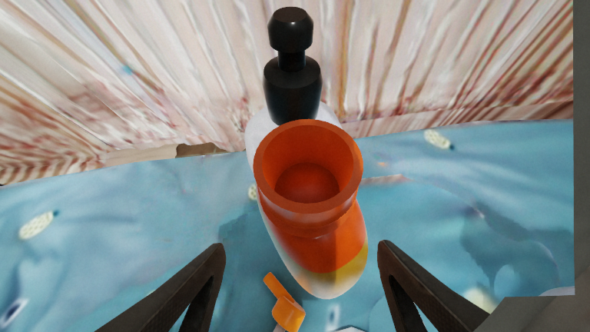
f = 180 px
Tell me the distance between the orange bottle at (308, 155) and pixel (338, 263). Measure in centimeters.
roughly 3.3 cm
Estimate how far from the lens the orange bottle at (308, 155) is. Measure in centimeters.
roughly 5.7 cm
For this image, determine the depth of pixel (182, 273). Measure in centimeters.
roughly 7.2 cm
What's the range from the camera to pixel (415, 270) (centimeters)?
roughly 7.0 cm
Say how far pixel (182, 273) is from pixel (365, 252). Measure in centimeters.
roughly 7.0 cm
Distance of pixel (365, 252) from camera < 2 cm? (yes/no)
no
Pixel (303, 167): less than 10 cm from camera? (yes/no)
yes
